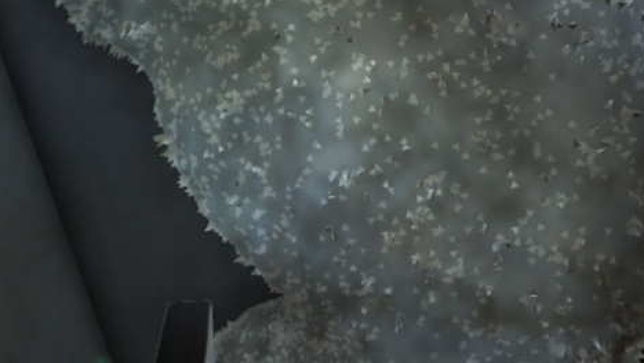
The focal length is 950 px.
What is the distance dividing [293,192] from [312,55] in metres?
0.02

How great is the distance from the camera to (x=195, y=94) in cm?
15.4

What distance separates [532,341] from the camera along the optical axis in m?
0.15

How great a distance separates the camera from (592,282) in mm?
146

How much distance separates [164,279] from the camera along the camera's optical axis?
24.0 centimetres

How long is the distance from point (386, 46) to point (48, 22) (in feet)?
0.31

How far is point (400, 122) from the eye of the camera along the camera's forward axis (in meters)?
0.15

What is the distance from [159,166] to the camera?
0.732 ft

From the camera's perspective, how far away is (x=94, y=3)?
16.6 cm

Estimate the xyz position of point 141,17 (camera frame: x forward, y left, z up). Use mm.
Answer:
(159, 31, 28)

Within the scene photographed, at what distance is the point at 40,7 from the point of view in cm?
20.8

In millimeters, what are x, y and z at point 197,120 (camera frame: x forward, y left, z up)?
(154, 20, 10)

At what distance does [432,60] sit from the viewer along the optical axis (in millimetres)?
148

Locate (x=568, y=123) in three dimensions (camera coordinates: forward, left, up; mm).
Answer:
(145, -37, 9)

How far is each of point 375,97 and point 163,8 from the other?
0.04m

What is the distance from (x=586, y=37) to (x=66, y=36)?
0.384 feet
